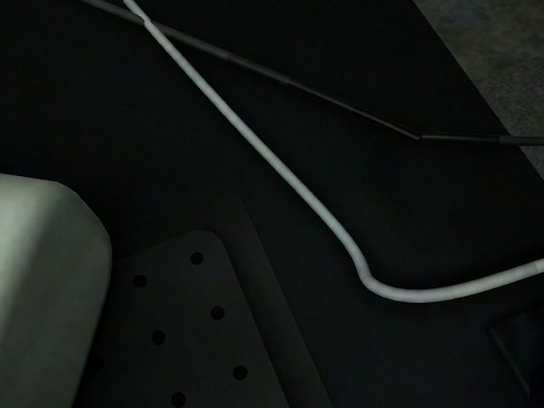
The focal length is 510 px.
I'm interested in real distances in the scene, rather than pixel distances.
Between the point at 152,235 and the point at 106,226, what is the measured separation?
0.076ft

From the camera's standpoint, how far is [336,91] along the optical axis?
0.878ft

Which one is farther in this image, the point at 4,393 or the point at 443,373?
the point at 443,373

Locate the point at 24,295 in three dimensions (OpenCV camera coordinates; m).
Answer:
(-0.070, 0.026, 0.146)

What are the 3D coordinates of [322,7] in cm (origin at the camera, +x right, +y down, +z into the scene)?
(2.9, -11.2, 29.1)

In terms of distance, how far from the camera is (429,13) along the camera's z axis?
164.3 cm

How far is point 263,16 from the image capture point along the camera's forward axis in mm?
289

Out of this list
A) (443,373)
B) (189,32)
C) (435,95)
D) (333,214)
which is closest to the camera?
(443,373)

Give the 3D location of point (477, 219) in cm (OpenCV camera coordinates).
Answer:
(9.6, 0.7, 23.7)

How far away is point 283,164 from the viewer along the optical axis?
9.66 inches

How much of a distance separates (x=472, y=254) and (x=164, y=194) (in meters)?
0.15

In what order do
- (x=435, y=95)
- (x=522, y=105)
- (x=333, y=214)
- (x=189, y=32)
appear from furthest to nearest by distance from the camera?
1. (x=522, y=105)
2. (x=189, y=32)
3. (x=435, y=95)
4. (x=333, y=214)

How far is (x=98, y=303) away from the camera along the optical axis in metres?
0.20

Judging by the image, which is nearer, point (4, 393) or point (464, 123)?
point (4, 393)

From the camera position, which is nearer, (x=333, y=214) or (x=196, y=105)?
(x=333, y=214)

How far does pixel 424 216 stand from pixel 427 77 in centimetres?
8.0

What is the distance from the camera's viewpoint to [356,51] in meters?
0.28

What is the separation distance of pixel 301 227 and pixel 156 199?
7.1 cm

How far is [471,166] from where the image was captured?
0.25 metres

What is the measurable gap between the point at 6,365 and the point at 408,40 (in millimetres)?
244

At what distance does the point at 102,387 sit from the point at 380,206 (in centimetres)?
14.3

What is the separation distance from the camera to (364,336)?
0.22 m

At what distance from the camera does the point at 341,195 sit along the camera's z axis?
0.24m
